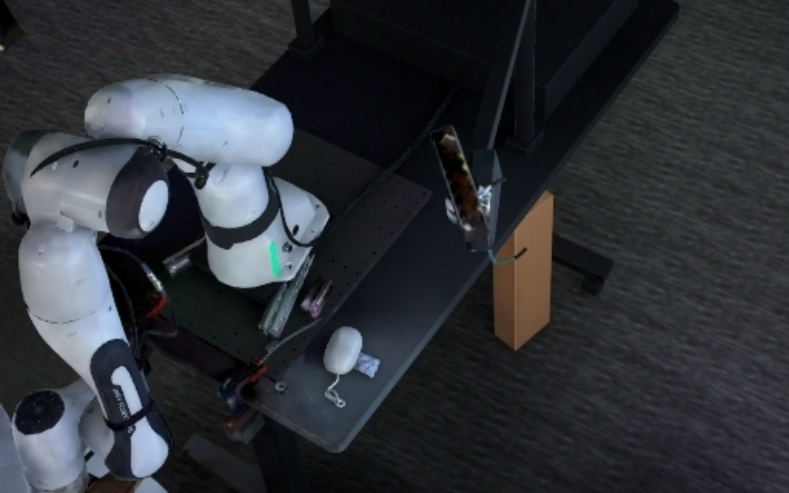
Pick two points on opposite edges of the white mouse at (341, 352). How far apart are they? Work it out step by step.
Physical span: about 12.4 cm
Edge pixels: (328, 398), (350, 326)
Span in pixels = sqrt((350 - 328)^2 + (398 - 326)^2) = 75 px
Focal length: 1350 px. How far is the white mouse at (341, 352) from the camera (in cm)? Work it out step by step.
Depth = focal length * physical span / span in pixels = 1350 * 12.4 / 75 = 223.2 cm
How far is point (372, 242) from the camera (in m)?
2.307
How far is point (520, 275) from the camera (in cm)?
300.1
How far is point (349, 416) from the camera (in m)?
2.117
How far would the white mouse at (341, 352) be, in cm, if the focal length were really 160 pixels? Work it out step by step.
Depth = focal length * physical span / span in pixels = 160 * 12.4 / 75 = 26.5 cm
